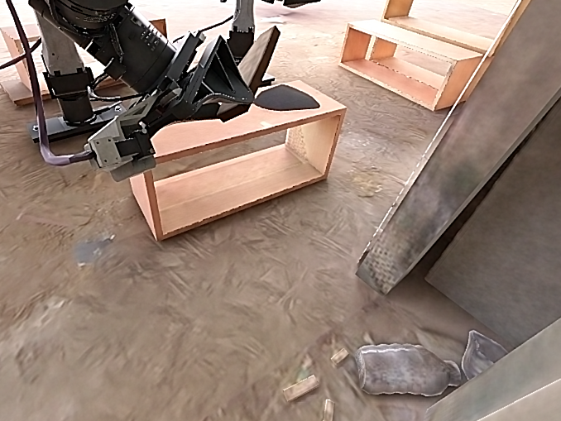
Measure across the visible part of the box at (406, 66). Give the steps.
Actual span ~ 19.6 cm
Endpoints: (398, 94), (417, 33)
Span in pixels = sqrt((417 - 398)**2 + (94 - 33)**2) = 64 px
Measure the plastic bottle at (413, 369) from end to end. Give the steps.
Actual span ~ 10.7 cm
Endpoints: (358, 368), (459, 371)
Span in pixels = sqrt((459 - 358)**2 + (371 - 368)**2) = 101 px
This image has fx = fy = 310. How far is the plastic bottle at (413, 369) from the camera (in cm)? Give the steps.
Distance = focal length * actual span / span in pixels = 310 * 10.7 / 101 = 32.8 cm
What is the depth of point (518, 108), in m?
0.24
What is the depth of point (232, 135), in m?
0.44
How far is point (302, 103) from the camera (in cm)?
52.0
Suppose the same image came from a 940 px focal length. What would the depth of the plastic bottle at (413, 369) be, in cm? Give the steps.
Distance = focal length * actual span / span in pixels = 940 * 10.7 / 101 = 99.6 cm
